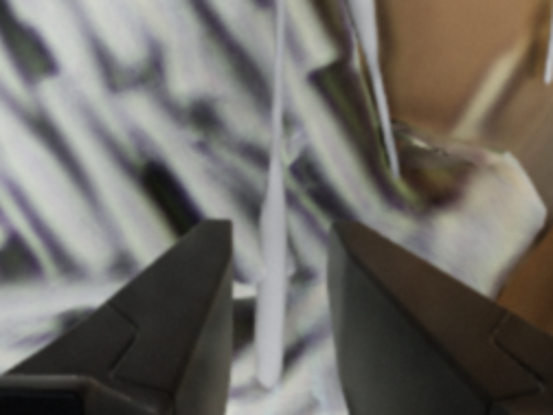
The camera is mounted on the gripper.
Is the gap between the camera and the surface at 545,45 smaller than 30 cm? yes
How far off is the thin white stick at pixel 275,279 from whoever took this picture? In cm, please. Leave out the unit. 15
Camera-to-surface at 104,238 range? In cm, please. Leave out the unit. 14
Can you tell me whether the surface at 382,47 or the surface at 163,312 is closer to the camera? surface at 163,312
depth of the surface at 400,214
In cm, please. Leave out the unit. 16
